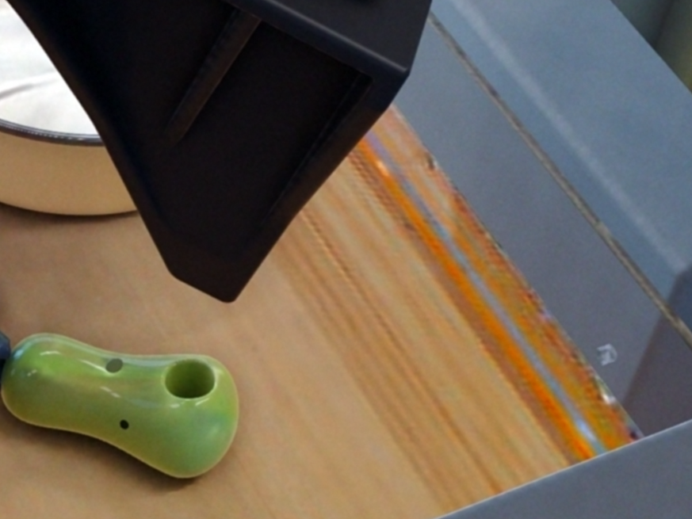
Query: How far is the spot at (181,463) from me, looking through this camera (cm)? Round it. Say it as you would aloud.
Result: forty-six centimetres
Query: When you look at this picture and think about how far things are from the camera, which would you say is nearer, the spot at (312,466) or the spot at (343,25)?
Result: the spot at (343,25)
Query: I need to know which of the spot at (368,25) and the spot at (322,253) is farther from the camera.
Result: the spot at (322,253)
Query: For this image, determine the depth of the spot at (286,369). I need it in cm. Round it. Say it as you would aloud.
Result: fifty centimetres
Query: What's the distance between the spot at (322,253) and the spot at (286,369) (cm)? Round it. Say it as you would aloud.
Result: three centimetres
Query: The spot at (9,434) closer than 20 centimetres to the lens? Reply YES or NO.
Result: NO
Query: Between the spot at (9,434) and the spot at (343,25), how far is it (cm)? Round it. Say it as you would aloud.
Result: sixteen centimetres
